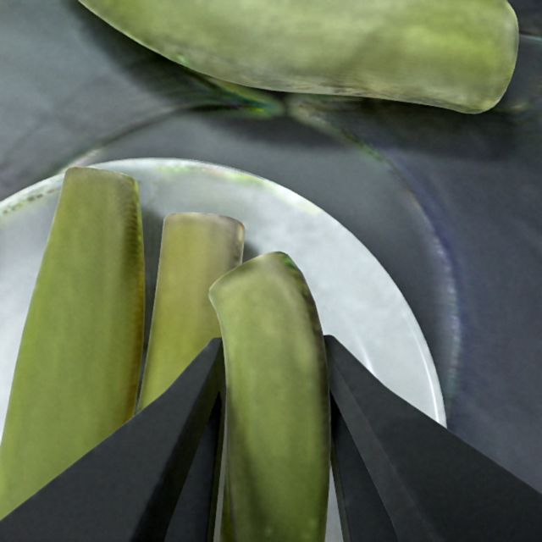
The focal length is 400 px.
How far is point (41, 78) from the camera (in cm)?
17.0
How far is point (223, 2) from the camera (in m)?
0.128
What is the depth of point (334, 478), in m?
0.097
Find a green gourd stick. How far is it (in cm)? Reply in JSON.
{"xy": [270, 478], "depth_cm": 8.6}
